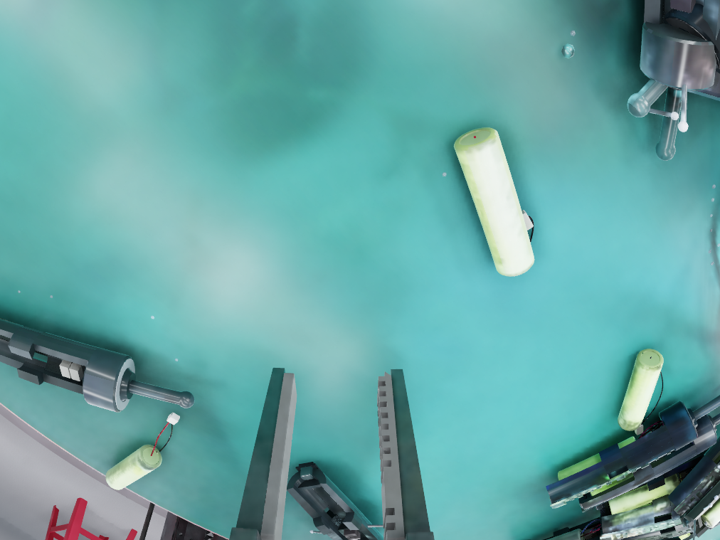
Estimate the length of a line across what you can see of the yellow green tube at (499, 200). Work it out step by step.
Real size ≈ 1.4 cm
Edges: (476, 209), (517, 195)
Size in the image = sqrt((517 - 476)^2 + (209 - 195)^2) = 43 px
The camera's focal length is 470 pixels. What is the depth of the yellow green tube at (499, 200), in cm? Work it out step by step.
Depth = focal length * real size / size in the image = 470 * 1.4 / 43 = 15.3 cm
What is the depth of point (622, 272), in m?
0.172
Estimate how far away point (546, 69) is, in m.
0.137
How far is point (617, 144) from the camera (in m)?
0.147
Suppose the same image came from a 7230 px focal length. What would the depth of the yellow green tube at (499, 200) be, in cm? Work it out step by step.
Depth = focal length * real size / size in the image = 7230 * 1.4 / 43 = 235.4 cm
